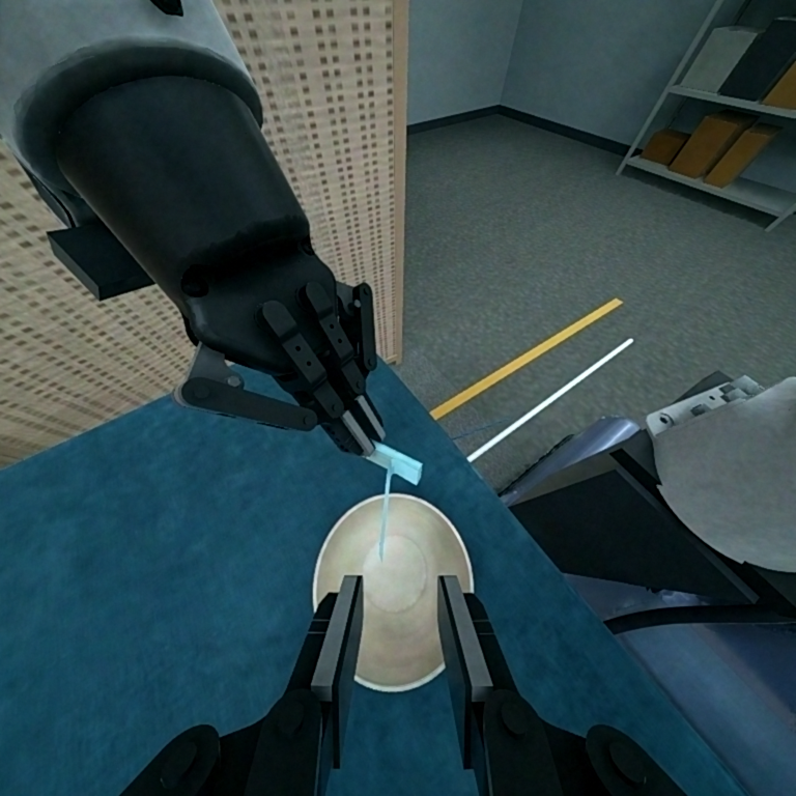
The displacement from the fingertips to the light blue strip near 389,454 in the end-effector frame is 1 cm left, 3 cm up and 8 cm forward.
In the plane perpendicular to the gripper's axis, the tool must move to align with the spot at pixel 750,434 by 29 cm right and 4 cm up.
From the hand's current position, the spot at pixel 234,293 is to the left.
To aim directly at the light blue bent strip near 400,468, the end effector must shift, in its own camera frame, up.
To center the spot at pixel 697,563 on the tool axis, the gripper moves 30 cm right and 10 cm down.
